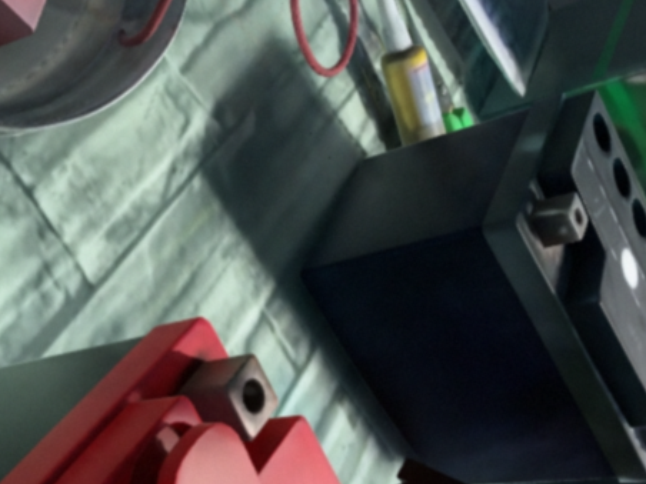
The dark battery near column 565, row 373 closer than 200 mm to the lens? Answer yes or no.
Answer: No
From the camera's point of view, which is nearer: the surface at column 32, row 434 or the yellow glue tube near column 408, row 90?
Answer: The surface at column 32, row 434
400 mm — is the surface at column 282, row 454 closer than that to the camera? Answer yes or no.
Answer: Yes
Has the surface at column 485, row 394 got more than 100 mm of space between it and the camera? Answer yes or no.
Answer: Yes
What's the 3D distance the dark battery near column 565, row 373 to the yellow glue tube near column 408, row 90 in millimetres?
Answer: 125 mm
